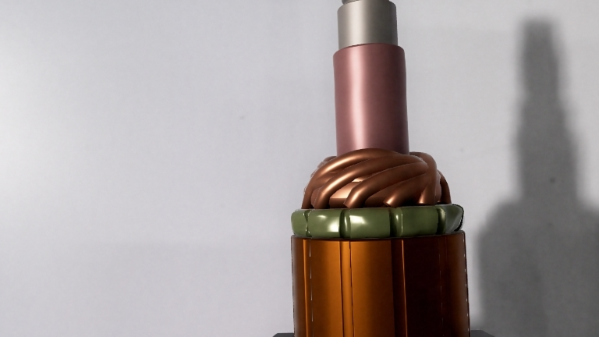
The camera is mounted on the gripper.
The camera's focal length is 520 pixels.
Looking through the camera, the copper wound rotor at (346, 269) is about 3.3 inches away.
The distance from the camera to point (593, 129) comes out to 6.0 inches.
Measured from the camera, point (157, 134) is 6.3 inches away.
